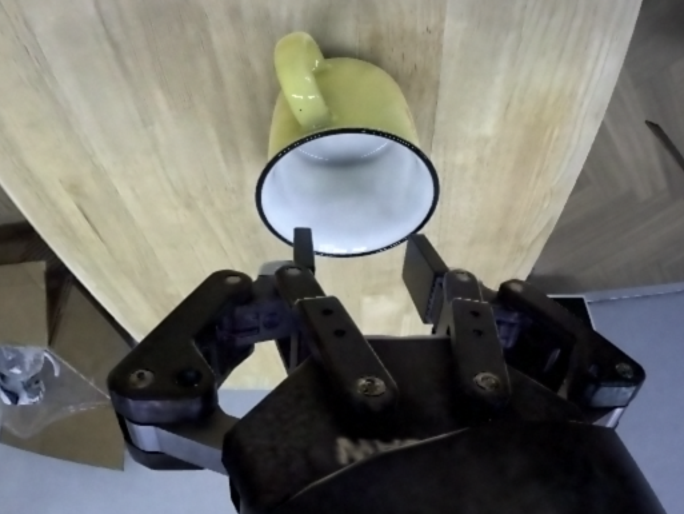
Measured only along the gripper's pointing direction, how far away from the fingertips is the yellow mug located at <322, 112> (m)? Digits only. 0.034
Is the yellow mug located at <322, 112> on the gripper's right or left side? left
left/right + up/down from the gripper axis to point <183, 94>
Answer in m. left: 0.099 and up: 0.060
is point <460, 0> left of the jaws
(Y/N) N
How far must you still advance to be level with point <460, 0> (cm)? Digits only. 8.0
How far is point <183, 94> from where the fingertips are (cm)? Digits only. 16.5
